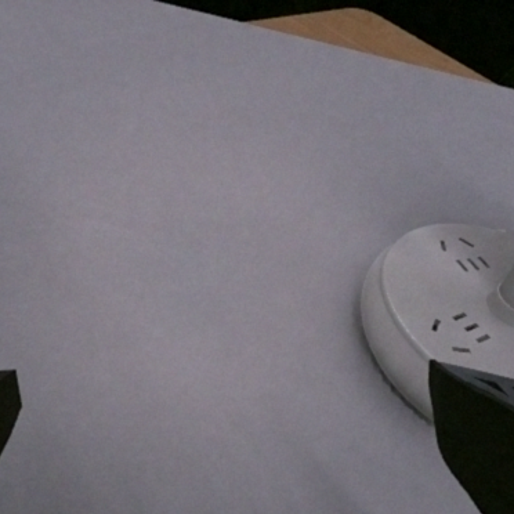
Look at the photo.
Up or down from the gripper's aim in the wrist cam: how far to pixel x=109, y=145?
Answer: 1.4 centimeters up
Up or down from the gripper's aim in the wrist cam: how far to pixel x=219, y=60?
1) 5.6 centimeters up 2) 5.6 centimeters down
Answer: 1)
How far across, left or right, is pixel x=274, y=281 from the jaws?
1) 3.1 centimeters to the right 2) 3.1 centimeters to the left
Answer: 1)
